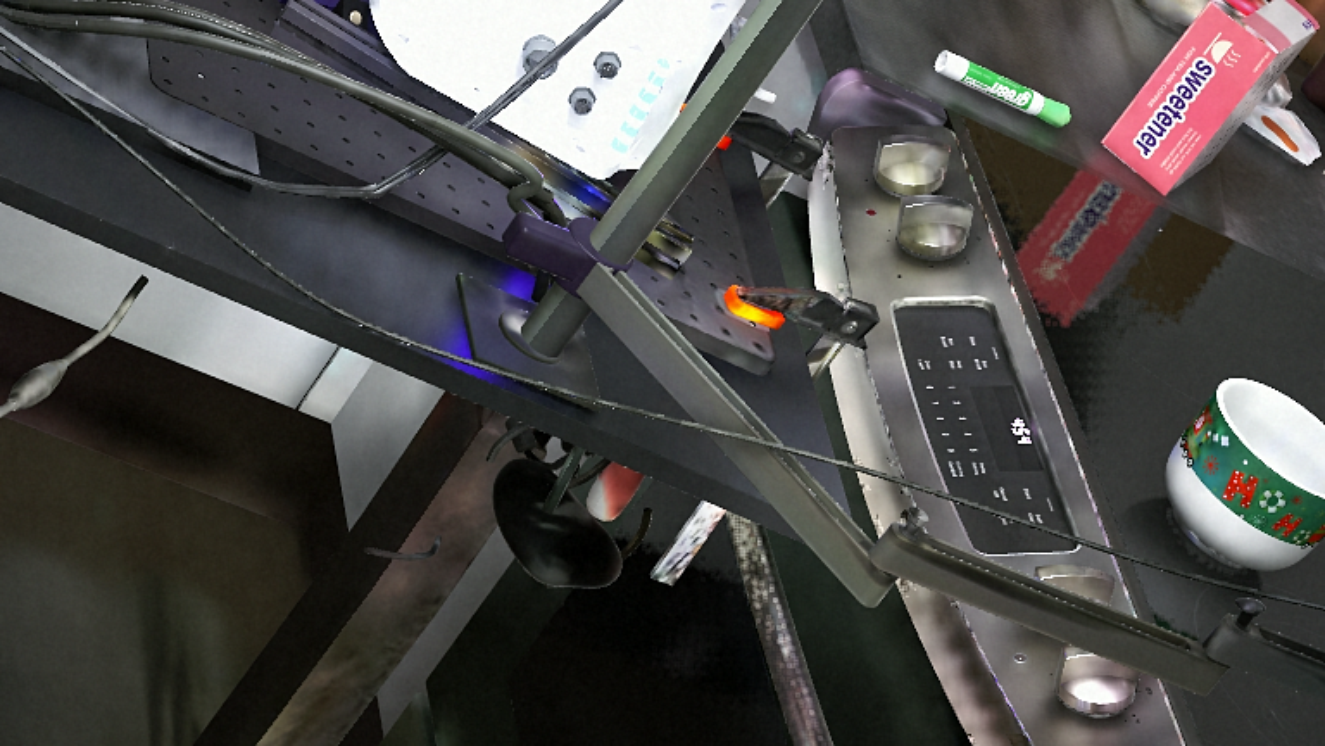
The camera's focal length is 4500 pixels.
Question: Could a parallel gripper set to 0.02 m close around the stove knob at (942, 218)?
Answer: No

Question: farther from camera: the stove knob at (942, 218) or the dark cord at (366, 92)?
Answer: The stove knob

